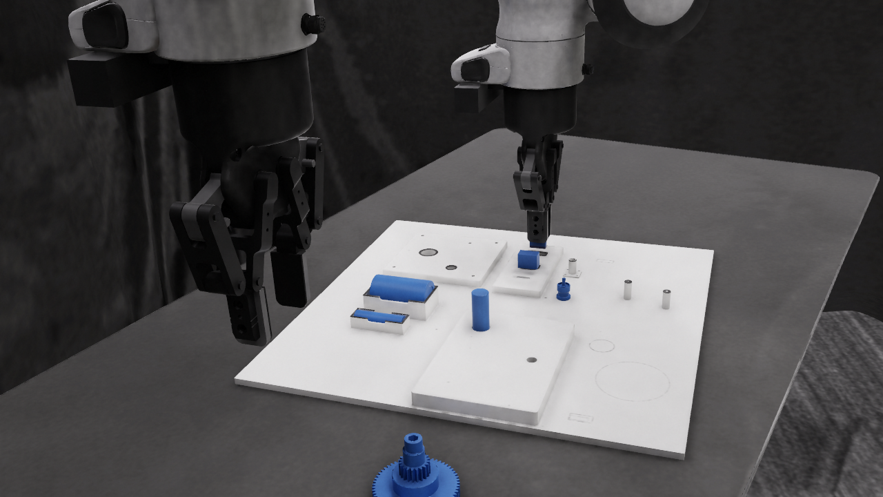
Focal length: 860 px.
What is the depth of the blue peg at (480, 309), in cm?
80.0
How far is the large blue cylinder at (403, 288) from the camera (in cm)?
86.0
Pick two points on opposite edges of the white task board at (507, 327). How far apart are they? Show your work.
Real size: about 38.2 cm
Edges: (314, 300), (699, 355)
Apparent size = sqrt((699 - 314)^2 + (355 - 300)^2) = 389 px
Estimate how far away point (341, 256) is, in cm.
100.9
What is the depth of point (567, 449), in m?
0.659
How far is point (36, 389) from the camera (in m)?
0.767
